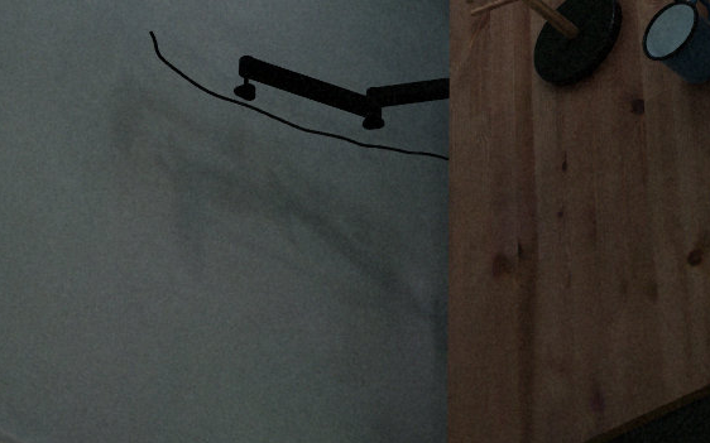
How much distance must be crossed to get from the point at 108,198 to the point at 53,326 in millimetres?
259

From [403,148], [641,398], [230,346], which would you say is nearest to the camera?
[641,398]

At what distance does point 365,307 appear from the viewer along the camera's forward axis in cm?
316.7

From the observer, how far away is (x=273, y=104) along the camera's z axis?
10.571 feet

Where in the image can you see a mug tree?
(562,49)

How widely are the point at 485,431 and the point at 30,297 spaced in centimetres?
63.4

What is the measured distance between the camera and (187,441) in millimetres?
2743

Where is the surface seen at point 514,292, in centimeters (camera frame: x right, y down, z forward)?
(22.0, 9.8, 272.4)

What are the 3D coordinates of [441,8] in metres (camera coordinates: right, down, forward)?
(0.163, -0.403, 3.733)

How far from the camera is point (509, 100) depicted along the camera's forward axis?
9.649ft

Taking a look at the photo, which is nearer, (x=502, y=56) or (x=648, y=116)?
(x=648, y=116)

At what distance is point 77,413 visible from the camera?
2616 millimetres

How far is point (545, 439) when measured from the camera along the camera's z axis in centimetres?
254.1

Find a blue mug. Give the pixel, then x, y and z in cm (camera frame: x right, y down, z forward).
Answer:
(694, 51), at (44.4, -22.3, 259.1)

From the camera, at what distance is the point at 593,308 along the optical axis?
101.97 inches

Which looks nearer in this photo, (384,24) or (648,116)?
(648,116)

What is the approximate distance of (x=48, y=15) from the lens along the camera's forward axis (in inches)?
114.80

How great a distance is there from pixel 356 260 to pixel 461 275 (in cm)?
40.3

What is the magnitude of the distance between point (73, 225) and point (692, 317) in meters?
0.879
